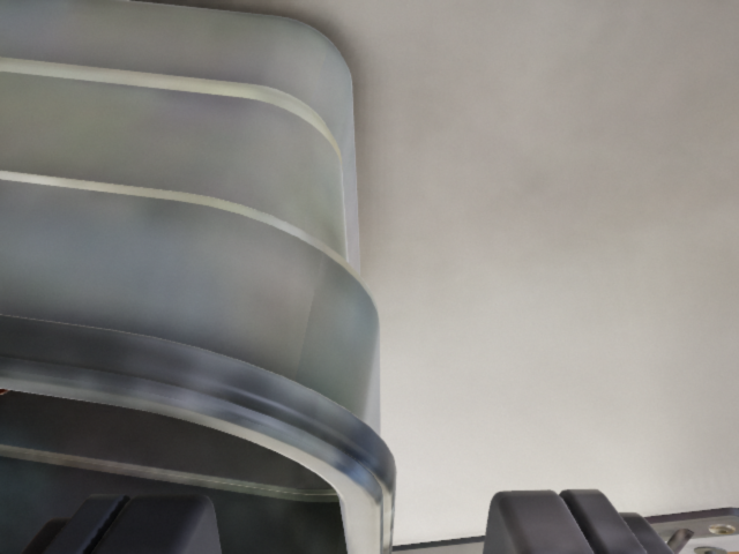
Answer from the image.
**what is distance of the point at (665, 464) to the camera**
8.9 in

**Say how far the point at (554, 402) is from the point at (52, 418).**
4.7 in

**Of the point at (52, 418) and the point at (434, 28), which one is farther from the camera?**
the point at (52, 418)

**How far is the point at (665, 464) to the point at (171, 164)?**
7.4 in

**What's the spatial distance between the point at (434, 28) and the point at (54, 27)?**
2.0 in

